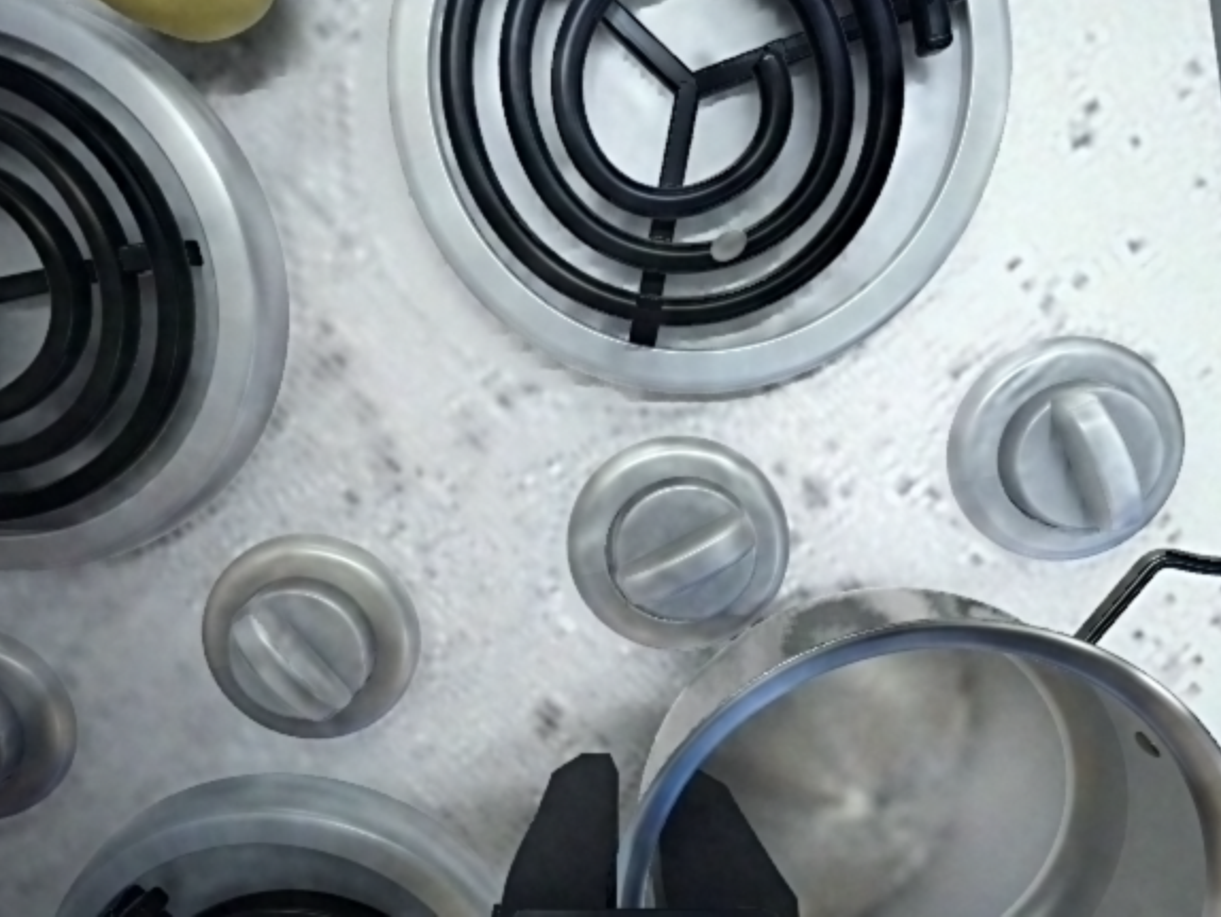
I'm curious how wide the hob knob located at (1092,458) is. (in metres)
0.035 m
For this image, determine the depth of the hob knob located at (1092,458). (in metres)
0.166 m
